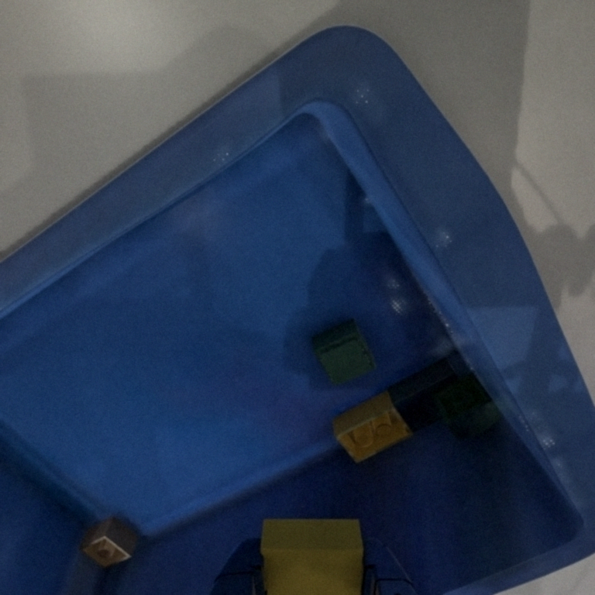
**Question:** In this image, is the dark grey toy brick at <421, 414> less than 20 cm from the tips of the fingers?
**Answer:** Yes

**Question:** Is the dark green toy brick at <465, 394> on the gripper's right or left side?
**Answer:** Confirmed: right.

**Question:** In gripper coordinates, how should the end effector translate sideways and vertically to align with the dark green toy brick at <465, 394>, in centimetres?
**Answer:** It's 5.3 cm to the right and 1.2 cm up in the gripper's frame.

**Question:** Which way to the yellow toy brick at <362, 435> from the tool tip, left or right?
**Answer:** Going by the photo, right.

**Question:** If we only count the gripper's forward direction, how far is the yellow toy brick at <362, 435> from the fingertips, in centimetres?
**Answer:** I'd say 5.3 cm.

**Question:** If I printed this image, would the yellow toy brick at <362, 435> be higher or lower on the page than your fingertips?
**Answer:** In the image, the yellow toy brick at <362, 435> appears higher than the fingertips.

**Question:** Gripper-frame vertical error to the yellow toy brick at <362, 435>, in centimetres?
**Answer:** The TCP, moving up or down in the gripper's frame to center on the yellow toy brick at <362, 435>, needs to go 1.6 cm down.

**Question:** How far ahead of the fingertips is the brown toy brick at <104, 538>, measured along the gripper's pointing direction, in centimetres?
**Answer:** Around 4.5 cm forward.

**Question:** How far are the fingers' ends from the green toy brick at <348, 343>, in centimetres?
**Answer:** The gap is 5.8 cm.

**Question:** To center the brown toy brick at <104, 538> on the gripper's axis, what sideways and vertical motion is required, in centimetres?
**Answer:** To line the gripper up with the brown toy brick at <104, 538> in its own frame, it should move 8.0 cm to the left and 6.4 cm down.

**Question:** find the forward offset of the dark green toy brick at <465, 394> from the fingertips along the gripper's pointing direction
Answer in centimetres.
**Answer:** Looks like 4.4 cm.

